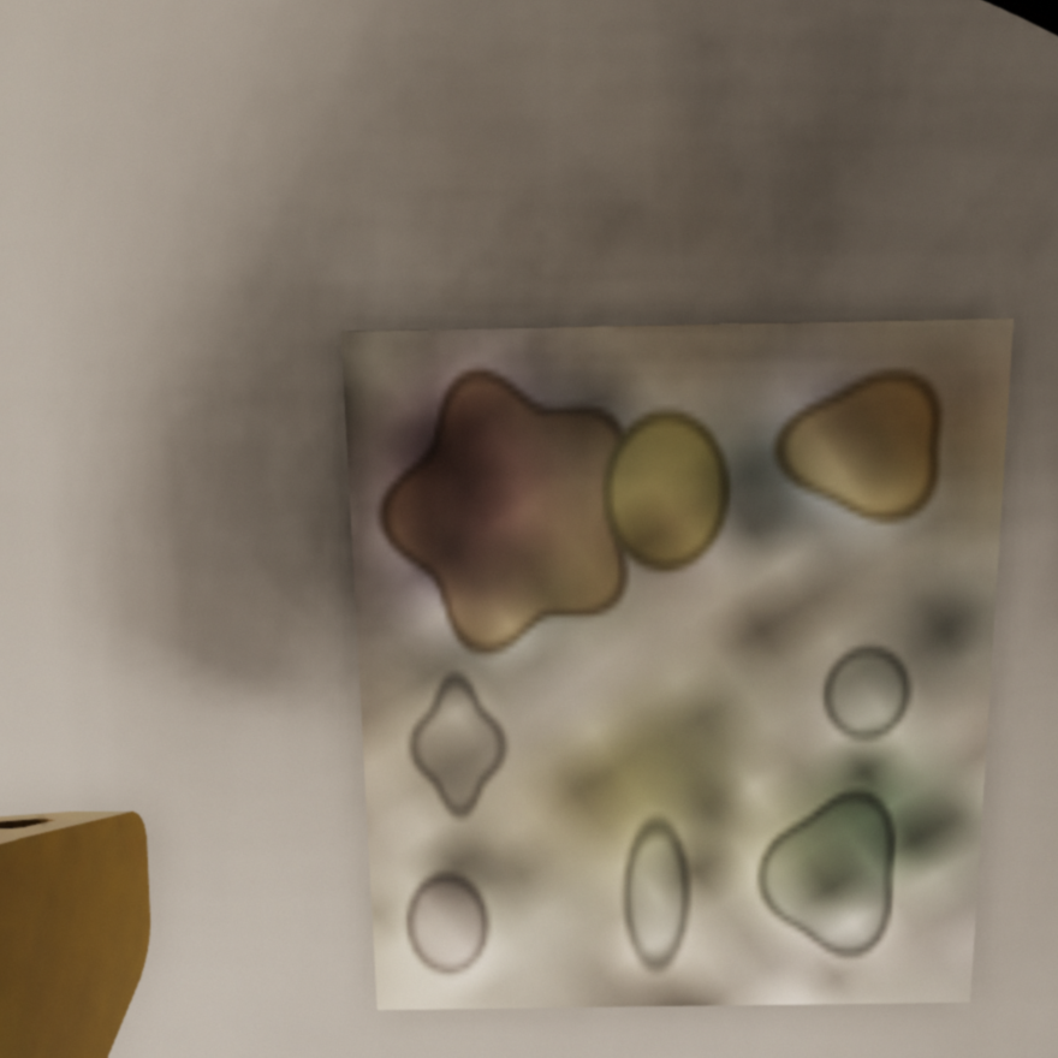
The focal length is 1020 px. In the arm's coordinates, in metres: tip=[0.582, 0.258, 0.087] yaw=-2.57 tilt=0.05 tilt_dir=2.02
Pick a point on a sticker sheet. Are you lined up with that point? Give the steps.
Sticker sheet: pixel (795, 612)
Going straight down, the gripper lands at: (642, 752)
Offset right in the picture ≈ 0.016 m
Offset up in the picture ≈ 0.016 m
Picture right, in the arm's axes = (cos(yaw), sin(yaw)) = (cos(-2.57), sin(-2.57)) = (-0.841, -0.541)
Picture up, in the arm's axes = (-sin(yaw), cos(yaw)) = (0.541, -0.841)
Move = offset right · picture right + offset up · picture up = 0.016 · (-0.841, -0.541) + 0.016 · (0.541, -0.841) = (-0.005, -0.022) m
Target = tip + move = (0.582, 0.258) + (-0.005, -0.022) = (0.577, 0.236) m
Length of the move = √((-0.005)² + (-0.022)²) = 0.023 m
Lined up (within 0.02 m)? 0.023 ≥ 0.02, so no
